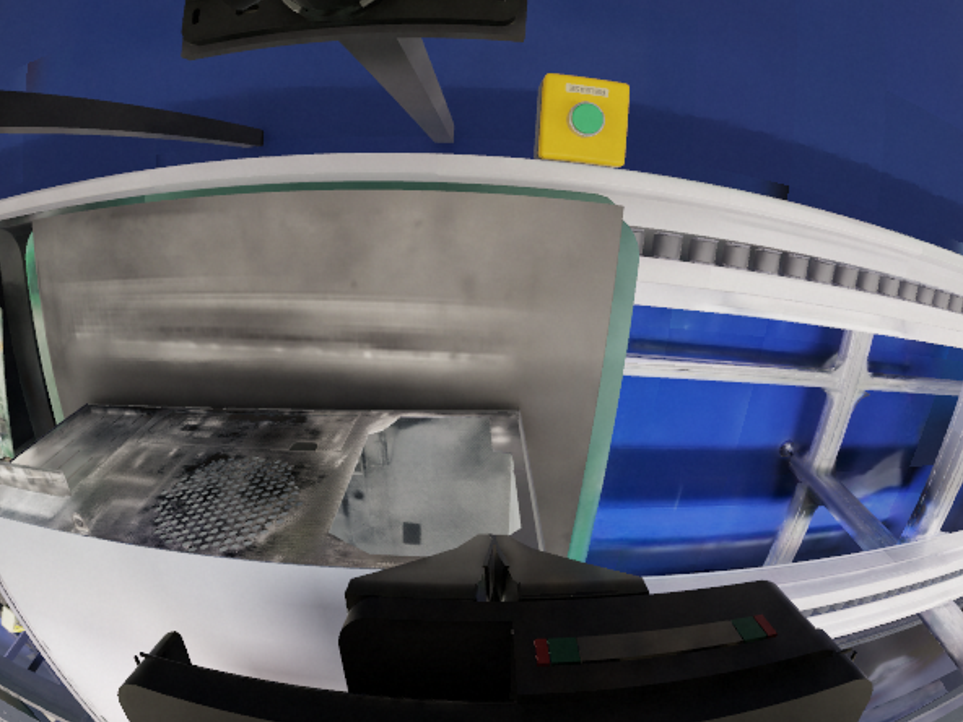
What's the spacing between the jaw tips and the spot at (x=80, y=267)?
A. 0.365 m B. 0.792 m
A. 0.365 m
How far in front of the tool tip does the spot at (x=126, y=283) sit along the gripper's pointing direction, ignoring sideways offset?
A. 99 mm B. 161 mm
B. 161 mm
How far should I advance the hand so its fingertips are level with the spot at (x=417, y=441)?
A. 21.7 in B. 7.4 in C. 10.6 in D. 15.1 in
B. 7.4 in
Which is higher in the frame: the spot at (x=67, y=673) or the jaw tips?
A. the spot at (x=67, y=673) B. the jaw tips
B. the jaw tips
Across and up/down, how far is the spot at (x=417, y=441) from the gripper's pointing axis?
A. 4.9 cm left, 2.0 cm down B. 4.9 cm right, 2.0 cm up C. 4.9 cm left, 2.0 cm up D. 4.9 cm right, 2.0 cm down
A. 4.9 cm left, 2.0 cm down
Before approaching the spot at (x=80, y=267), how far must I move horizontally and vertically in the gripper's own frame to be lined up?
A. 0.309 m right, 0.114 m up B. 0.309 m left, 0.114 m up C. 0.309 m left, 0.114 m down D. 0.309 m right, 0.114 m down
B. 0.309 m left, 0.114 m up
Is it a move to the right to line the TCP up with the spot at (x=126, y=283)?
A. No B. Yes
A. No
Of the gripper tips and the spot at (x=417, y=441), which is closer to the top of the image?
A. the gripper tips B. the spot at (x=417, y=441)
B. the spot at (x=417, y=441)
